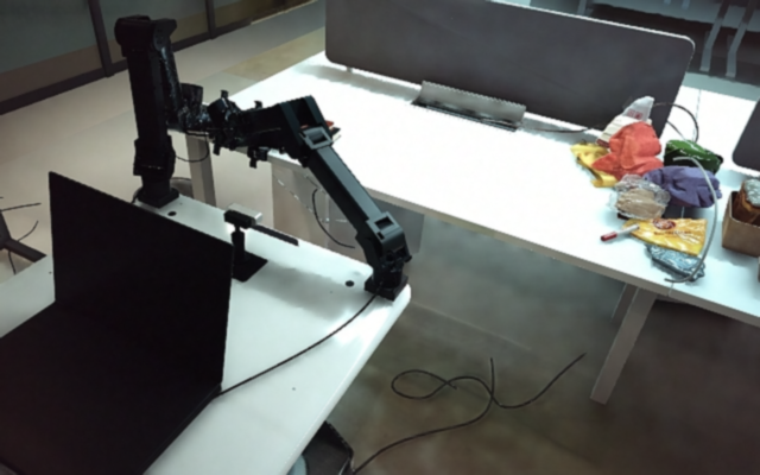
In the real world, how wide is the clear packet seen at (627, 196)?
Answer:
0.14 m.
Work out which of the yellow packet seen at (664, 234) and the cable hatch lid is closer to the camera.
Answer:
The yellow packet.
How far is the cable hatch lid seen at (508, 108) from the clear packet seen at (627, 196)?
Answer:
0.61 m.
